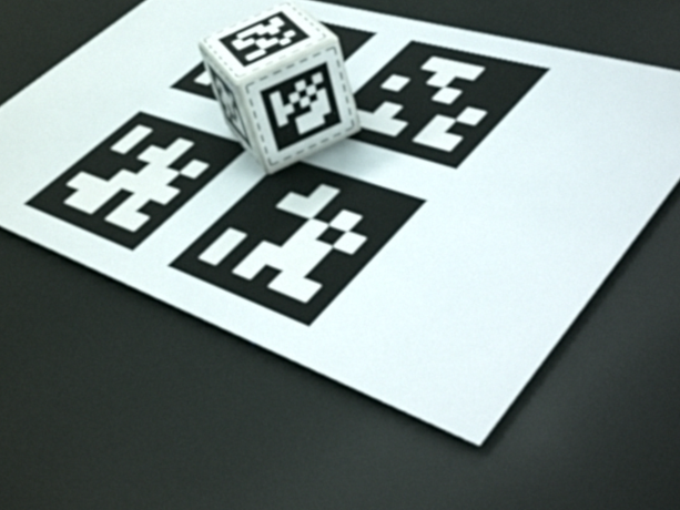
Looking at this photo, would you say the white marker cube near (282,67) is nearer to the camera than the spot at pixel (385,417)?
No

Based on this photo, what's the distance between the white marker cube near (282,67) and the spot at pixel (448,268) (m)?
Around 0.069 metres

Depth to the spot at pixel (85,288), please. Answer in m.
Around 0.268 metres

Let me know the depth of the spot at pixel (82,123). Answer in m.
Around 0.324 metres

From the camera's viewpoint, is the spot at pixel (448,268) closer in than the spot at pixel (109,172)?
Yes

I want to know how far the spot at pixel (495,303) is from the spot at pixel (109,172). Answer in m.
Around 0.128 metres

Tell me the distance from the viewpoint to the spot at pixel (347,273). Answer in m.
Around 0.247 metres

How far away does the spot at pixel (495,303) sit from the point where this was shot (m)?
Around 0.229 metres

